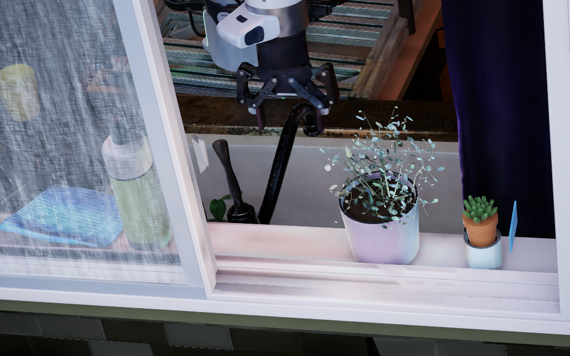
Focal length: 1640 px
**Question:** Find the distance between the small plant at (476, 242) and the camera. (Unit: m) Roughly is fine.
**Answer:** 2.1 meters

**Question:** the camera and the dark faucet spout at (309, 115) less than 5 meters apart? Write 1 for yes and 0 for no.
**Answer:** 1

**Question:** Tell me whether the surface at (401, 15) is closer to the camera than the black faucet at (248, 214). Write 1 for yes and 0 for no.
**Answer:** 0

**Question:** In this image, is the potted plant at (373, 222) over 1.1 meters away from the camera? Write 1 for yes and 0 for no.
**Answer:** 1

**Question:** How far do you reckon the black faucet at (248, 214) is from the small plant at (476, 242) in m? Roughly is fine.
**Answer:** 0.4 meters

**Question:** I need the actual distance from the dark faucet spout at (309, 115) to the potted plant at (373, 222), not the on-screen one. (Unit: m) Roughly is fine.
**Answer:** 0.4 meters

